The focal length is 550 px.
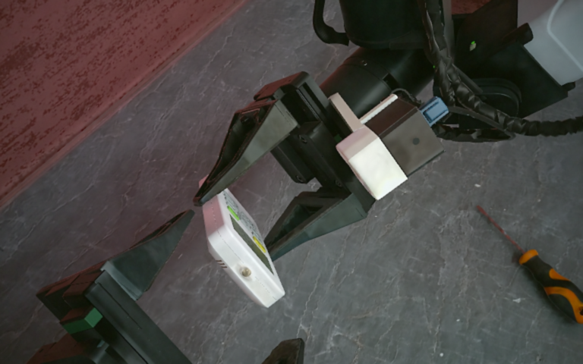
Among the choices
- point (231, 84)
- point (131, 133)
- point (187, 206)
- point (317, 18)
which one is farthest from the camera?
point (231, 84)

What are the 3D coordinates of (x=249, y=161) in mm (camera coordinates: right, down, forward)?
(-26, -12, 339)

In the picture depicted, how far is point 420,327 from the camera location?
50.9 centimetres

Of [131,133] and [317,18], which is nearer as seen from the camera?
[317,18]

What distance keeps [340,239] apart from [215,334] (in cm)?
15.8

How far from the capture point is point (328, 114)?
1.165 ft

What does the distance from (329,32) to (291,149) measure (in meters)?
0.089

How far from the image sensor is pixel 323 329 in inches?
20.16

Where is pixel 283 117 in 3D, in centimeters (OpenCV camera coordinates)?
(-0.5, -4.0, 33.8)

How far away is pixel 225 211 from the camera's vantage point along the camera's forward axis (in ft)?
1.041

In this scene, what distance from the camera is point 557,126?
13.23 inches

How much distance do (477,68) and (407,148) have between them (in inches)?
4.39

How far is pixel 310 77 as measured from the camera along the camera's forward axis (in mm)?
347

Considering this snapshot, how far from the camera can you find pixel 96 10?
0.649 m

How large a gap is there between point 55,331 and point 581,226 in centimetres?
53.5

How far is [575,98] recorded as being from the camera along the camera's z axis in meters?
0.686

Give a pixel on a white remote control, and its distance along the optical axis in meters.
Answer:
(238, 239), 0.288 meters

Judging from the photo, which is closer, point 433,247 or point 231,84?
point 433,247
